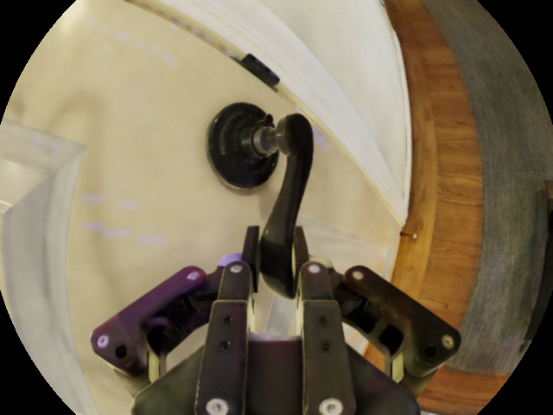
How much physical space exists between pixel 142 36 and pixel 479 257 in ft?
3.572

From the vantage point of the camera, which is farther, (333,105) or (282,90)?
(333,105)

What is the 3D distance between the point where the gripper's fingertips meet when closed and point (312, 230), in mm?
112

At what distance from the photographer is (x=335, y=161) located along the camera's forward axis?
0.803 ft

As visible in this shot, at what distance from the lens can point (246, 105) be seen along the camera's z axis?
13.1cm

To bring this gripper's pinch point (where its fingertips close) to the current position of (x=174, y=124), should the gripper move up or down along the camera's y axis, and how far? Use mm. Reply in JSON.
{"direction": "up", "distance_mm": 72}

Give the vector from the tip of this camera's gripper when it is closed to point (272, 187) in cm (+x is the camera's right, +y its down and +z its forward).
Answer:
(-0.3, -3.8, 4.1)

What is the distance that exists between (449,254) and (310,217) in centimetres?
84.5

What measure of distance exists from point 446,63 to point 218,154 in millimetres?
1504

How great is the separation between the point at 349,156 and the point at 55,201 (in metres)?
0.326

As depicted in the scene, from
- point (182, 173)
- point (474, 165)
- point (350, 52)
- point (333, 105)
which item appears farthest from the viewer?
point (474, 165)

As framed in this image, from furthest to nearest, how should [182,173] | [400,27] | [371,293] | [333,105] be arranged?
[400,27]
[333,105]
[182,173]
[371,293]

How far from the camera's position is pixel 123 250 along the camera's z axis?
0.288 ft

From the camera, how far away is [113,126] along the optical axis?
7.6cm

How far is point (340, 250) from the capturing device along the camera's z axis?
0.301 m

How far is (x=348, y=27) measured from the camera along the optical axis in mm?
277

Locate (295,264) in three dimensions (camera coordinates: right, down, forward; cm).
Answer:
(0.9, 2.6, 8.9)

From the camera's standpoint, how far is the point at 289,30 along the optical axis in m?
0.141

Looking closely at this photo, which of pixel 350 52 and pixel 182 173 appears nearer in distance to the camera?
pixel 182 173

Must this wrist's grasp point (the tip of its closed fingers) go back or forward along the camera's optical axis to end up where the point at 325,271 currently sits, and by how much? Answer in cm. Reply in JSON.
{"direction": "back", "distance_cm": 4.8}

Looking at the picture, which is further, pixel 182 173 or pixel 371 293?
pixel 182 173

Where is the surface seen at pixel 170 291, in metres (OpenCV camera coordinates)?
(-0.041, 0.033, 0.065)

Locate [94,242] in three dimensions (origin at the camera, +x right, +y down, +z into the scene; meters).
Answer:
(-0.099, 0.019, 0.075)

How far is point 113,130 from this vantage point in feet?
0.252

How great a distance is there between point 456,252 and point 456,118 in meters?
0.677

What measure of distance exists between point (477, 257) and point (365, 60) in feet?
2.865

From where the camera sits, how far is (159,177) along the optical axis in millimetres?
101
